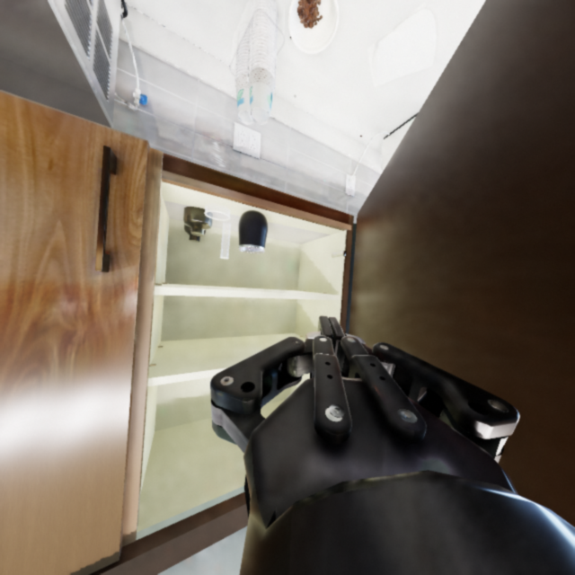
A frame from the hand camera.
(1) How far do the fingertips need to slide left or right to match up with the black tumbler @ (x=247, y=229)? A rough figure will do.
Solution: It comes to 0.17m left.
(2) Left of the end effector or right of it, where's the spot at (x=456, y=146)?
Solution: For the spot at (x=456, y=146), it's right.
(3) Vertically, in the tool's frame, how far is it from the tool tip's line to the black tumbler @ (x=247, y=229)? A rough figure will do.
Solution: A correction of 0.10m up.
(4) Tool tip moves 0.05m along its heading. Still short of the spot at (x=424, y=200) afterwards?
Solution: yep
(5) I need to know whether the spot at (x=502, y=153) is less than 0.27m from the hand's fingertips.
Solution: yep
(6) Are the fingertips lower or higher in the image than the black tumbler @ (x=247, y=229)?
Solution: In the image, the fingertips appear lower than the black tumbler @ (x=247, y=229).
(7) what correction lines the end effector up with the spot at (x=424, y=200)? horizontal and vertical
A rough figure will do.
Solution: Roughly 0.14m right and 0.12m up.
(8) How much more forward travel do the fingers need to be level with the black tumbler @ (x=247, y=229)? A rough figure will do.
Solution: Roughly 0.39m ahead of the tips.
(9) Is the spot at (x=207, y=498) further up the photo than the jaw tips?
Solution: Nope.
